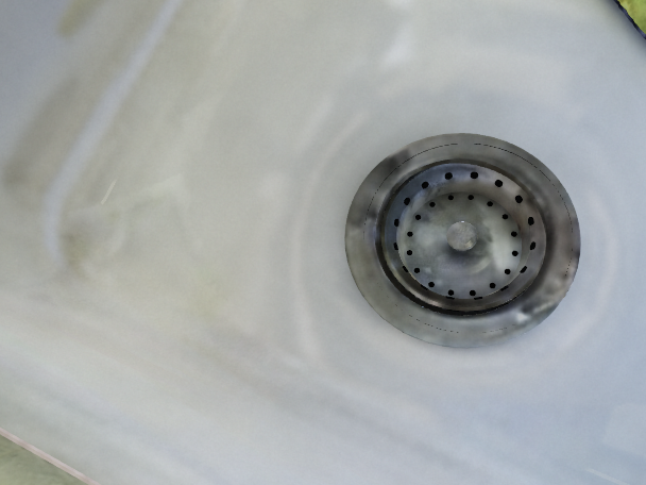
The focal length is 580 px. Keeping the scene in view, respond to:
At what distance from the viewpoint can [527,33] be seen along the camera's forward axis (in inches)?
12.32

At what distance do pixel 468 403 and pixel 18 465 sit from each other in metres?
0.20

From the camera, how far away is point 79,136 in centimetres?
30.3

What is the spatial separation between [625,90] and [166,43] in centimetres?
25.0

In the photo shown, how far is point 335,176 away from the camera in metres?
0.30

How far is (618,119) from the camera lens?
28.9 cm

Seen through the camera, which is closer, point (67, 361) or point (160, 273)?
point (67, 361)

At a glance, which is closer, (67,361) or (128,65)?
(67,361)

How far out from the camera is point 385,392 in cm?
26.1

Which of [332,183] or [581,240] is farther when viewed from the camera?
[332,183]

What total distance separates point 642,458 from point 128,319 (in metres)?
0.23

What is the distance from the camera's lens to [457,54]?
1.036 ft

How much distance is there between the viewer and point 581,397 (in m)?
0.25

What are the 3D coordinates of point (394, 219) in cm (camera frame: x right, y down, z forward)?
(3.7, -1.2, 30.1)

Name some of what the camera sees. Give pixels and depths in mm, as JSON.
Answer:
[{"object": "metal strainer", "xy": [470, 236], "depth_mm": 293}]

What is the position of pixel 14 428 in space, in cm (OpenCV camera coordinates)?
(-5.9, 3.6, 11.1)

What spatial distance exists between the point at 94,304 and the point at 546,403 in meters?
0.21

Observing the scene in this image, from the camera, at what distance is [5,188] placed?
27.3 centimetres
